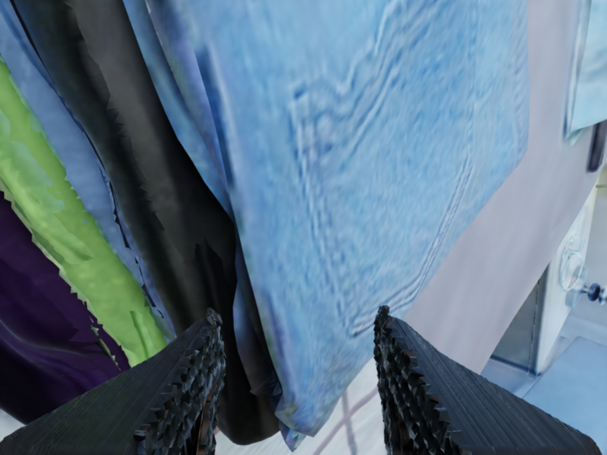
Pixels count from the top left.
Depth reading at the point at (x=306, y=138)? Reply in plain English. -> Approximately 8.5 in.
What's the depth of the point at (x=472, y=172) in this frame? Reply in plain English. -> I'd estimate 14.0 in.
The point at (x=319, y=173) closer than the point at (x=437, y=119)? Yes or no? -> Yes
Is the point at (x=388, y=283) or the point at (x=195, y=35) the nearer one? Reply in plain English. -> The point at (x=195, y=35), by the look of it.
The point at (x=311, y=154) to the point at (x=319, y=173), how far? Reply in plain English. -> I get 0.4 in.
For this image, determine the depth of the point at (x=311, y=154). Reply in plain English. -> Looks like 8.7 in.
